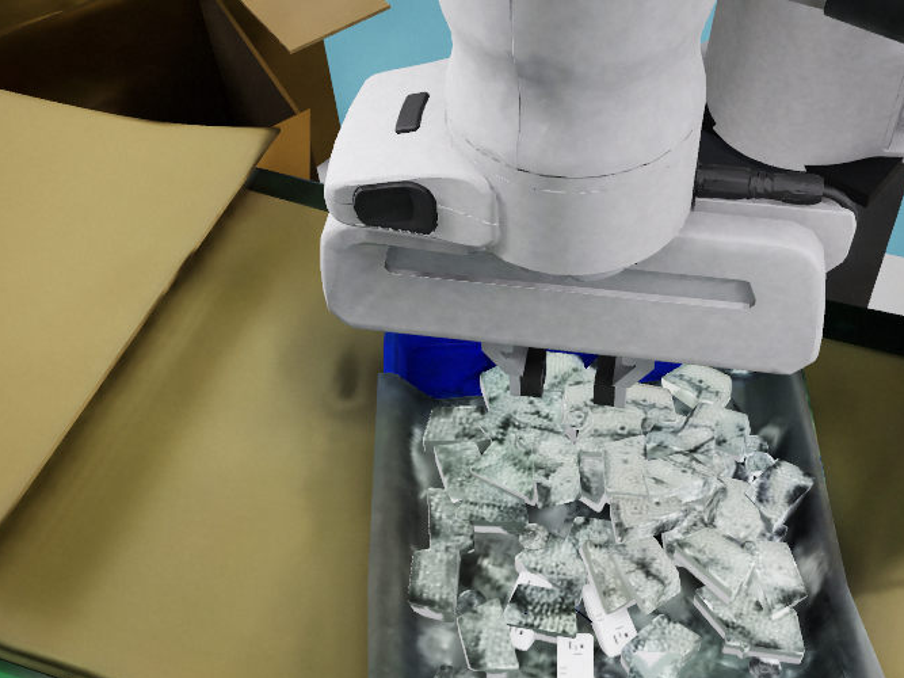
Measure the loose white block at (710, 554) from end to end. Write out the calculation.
True size: about 3.8 cm
Edges: (687, 535), (745, 584)
Size in pixels = sqrt((745 - 687)^2 + (584 - 535)^2) = 76 px
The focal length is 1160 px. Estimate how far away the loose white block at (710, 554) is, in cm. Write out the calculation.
Distance from the camera = focal length * true size / size in pixels = 1160 * 3.8 / 76 = 58.0 cm
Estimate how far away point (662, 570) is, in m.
0.58
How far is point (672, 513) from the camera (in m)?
0.60
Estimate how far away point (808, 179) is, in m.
0.41
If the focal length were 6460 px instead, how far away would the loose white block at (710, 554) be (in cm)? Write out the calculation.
Distance from the camera = focal length * true size / size in pixels = 6460 * 3.8 / 76 = 323.0 cm
